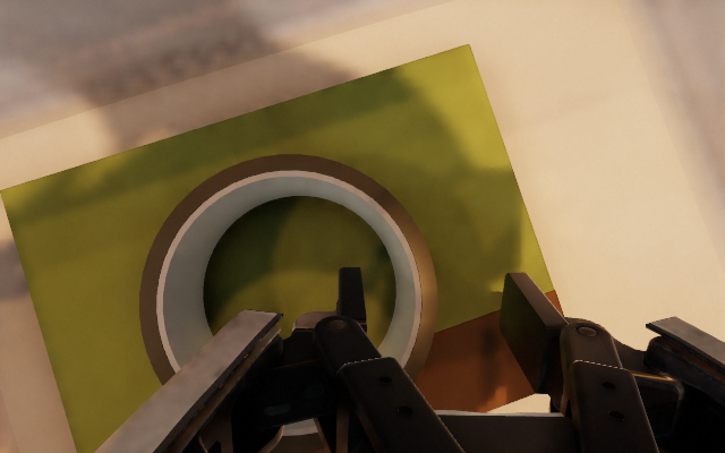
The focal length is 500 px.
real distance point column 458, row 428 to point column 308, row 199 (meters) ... 0.125
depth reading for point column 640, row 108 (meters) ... 0.252
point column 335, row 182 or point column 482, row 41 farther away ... point column 482, row 41
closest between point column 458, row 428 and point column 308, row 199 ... point column 458, row 428
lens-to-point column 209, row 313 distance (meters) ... 0.197
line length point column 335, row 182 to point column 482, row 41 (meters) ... 0.140
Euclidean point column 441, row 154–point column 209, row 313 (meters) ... 0.112
